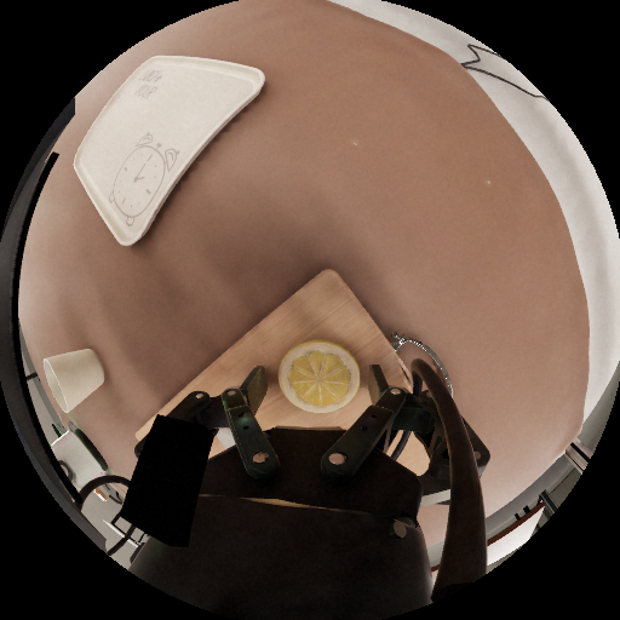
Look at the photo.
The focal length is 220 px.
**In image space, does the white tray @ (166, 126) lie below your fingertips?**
No.

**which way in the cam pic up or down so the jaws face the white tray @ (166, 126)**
Up.

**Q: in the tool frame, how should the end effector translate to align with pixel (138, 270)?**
Left: 18.3 cm; up: 8.5 cm.

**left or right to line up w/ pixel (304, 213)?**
Left.

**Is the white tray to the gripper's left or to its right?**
Left.

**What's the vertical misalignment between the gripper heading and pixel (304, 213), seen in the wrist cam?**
Up: 12.0 cm.

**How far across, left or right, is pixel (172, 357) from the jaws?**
Left: 14.6 cm.

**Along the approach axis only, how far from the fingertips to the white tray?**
Approx. 0.8 cm.

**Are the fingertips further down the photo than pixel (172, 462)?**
No.

